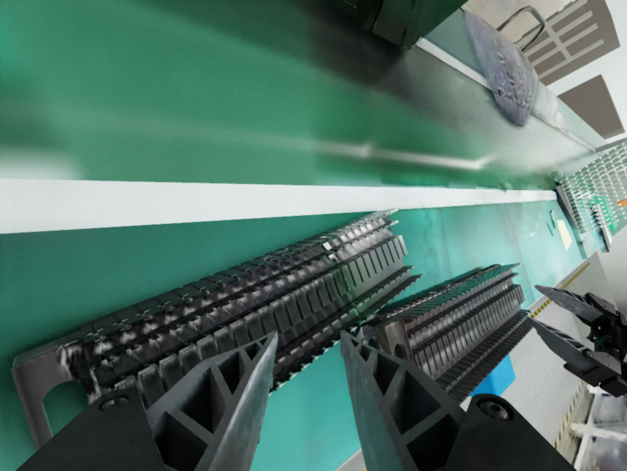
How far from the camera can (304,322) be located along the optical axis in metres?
0.306

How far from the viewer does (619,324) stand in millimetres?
361

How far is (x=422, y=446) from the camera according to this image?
52 mm

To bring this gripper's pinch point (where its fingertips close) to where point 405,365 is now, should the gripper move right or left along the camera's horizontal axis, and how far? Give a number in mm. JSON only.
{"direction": "right", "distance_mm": 27}

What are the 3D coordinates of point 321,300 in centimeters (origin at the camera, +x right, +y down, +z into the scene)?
(0.9, 7.6, 31.0)

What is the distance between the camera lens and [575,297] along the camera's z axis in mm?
391

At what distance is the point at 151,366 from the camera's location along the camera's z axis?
20.8 centimetres

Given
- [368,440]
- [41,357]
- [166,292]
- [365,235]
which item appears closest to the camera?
[368,440]

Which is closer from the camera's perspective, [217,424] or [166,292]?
[217,424]

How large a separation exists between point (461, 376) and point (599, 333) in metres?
0.198

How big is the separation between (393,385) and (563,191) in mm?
1676

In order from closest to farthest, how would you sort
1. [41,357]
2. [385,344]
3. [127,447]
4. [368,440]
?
[127,447], [368,440], [41,357], [385,344]

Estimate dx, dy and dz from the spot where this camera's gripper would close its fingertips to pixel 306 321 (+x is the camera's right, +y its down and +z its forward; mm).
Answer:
(-6, 51, 194)

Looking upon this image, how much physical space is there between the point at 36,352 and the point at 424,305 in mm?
398

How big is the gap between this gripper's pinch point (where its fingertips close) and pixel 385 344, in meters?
0.232

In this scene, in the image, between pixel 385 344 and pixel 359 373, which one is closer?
pixel 359 373

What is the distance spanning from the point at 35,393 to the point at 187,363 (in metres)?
0.090

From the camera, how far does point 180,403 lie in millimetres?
61

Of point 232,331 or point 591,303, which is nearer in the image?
point 232,331

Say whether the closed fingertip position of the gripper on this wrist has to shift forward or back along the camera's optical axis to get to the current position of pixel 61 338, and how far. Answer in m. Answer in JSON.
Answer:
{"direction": "forward", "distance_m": 0.078}

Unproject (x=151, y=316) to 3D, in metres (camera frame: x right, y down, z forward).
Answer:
(-0.124, 0.062, 0.203)

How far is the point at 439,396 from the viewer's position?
61mm

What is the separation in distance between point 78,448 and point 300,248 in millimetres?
267

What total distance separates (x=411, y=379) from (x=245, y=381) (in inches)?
1.70

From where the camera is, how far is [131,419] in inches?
1.80

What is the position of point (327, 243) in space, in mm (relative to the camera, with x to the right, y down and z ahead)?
(19, 11, 346)

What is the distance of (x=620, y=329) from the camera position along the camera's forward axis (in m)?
0.346
